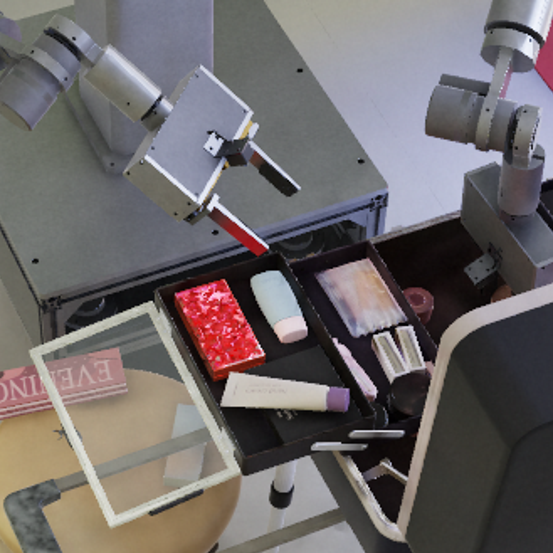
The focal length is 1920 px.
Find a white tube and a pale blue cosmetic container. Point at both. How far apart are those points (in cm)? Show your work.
White tube: pixel (258, 390), depth ≈ 208.9 cm
Pale blue cosmetic container: pixel (281, 308), depth ≈ 216.8 cm
Difference in the image plane ≈ 9.9 cm
Depth difference = 216.8 - 208.9 = 7.9 cm
Straight-line distance = √(difference in the image plane² + depth difference²) = √(9.9² + 7.9²) = 12.7 cm
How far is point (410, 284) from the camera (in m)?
2.392
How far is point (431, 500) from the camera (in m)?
1.903
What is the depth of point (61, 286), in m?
2.523
